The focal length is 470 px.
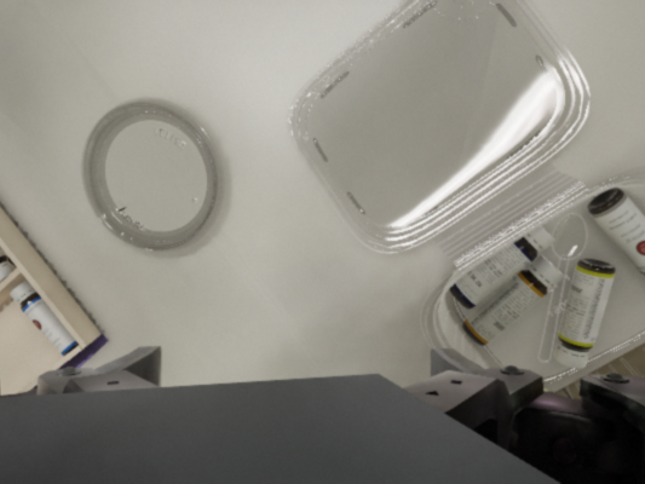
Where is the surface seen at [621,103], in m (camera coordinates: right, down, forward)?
(0.200, -0.093, 0.318)

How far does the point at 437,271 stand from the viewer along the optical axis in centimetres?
36.9

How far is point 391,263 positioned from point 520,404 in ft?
0.929

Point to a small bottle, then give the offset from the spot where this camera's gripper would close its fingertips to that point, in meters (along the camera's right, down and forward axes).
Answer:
[595,277], offset (0.195, -0.020, 0.162)

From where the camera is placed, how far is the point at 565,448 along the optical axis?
10.0 cm

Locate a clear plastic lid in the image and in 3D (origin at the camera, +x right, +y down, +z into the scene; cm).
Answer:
[168,205], at (-13.1, -3.1, 39.4)

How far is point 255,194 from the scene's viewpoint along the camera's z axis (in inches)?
14.98

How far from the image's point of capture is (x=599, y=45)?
312mm

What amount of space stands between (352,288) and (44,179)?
29.2cm

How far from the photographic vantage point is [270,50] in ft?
1.150

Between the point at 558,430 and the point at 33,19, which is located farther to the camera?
the point at 33,19

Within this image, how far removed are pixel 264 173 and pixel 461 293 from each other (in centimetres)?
17.8

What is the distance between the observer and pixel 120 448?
0.028m

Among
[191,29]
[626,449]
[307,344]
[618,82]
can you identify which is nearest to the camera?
[626,449]

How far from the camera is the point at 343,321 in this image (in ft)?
1.293

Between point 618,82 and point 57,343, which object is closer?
point 618,82

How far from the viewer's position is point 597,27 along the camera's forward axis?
1.017 feet

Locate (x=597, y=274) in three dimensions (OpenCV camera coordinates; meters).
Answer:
(0.187, 0.022, 0.323)

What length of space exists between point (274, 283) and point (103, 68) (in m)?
0.225
